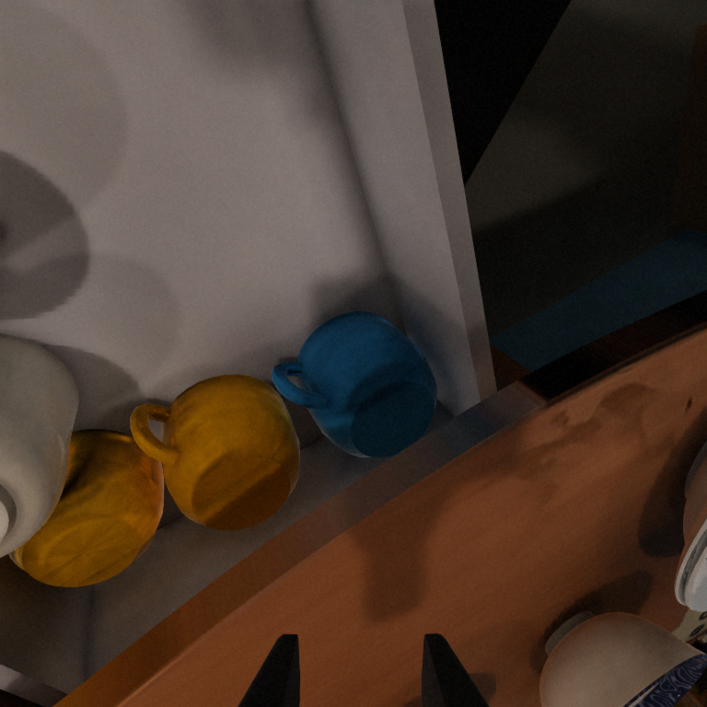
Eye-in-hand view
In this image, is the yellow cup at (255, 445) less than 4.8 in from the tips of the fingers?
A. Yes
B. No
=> B
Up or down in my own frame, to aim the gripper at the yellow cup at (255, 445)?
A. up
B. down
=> B
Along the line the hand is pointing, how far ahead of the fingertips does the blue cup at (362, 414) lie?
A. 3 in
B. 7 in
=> B
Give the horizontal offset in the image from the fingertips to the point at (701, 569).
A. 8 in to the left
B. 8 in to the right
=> B
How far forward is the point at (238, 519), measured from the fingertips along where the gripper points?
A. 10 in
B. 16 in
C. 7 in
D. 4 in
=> C
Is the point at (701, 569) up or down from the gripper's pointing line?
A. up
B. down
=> B
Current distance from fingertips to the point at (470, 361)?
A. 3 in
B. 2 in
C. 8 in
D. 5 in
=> C
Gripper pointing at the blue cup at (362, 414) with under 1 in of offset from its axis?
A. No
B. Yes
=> A
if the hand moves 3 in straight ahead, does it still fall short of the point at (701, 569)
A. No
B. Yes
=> B
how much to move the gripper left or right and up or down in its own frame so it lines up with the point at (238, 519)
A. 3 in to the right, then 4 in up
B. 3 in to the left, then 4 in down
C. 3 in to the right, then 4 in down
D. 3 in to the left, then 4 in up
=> B
